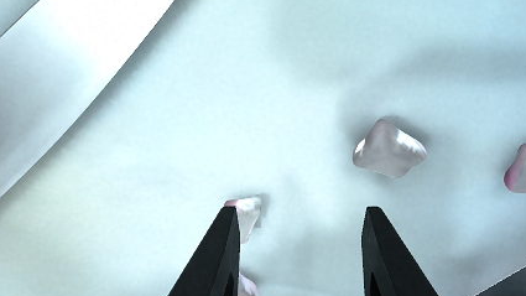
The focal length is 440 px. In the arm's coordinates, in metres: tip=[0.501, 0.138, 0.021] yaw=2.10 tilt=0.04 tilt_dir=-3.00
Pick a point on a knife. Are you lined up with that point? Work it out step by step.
Knife: pixel (31, 97)
Spot straight below the gripper: (297, 96)
Offset right in the picture ≈ -0.082 m
Offset up in the picture ≈ 0.008 m
Picture right, in the arm's axes = (cos(yaw), sin(yaw)) = (cos(2.10), sin(2.10)) = (-0.505, 0.863)
Picture up, in the arm's axes = (-sin(yaw), cos(yaw)) = (-0.863, -0.505)
Move = offset right × picture right + offset up × picture up = -0.082 × (-0.505, 0.863) + 0.008 × (-0.863, -0.505) = (0.035, -0.075) m
Target = tip + move = (0.501, 0.138) + (0.035, -0.075) = (0.536, 0.063) m
Distance to move = √(0.035² + (-0.075)²) = 0.083 m
Lined up (within 0.02 m)? 0.083 ≥ 0.02, so no
